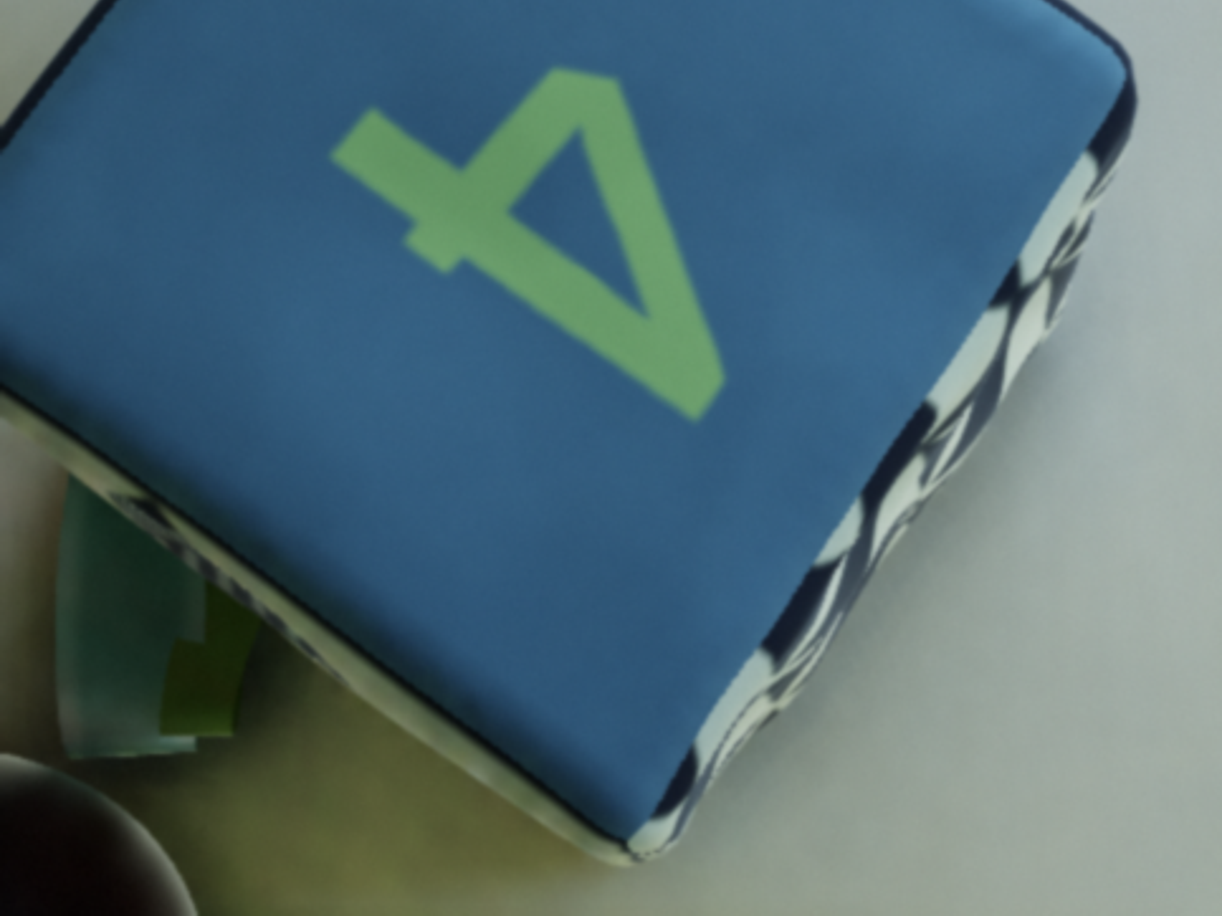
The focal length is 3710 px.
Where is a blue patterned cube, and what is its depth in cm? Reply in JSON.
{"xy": [704, 208], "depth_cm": 31.0}
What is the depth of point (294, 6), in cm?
31.4
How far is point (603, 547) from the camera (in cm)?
30.4
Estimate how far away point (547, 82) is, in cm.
31.2
